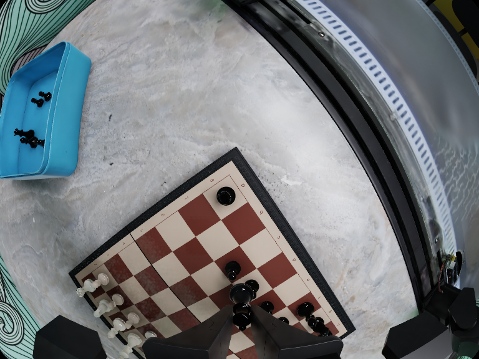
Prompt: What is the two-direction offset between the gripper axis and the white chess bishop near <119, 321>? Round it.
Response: It's 16 cm to the left and 9 cm down in the gripper's frame.

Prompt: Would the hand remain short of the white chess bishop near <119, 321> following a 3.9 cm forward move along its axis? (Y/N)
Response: Y

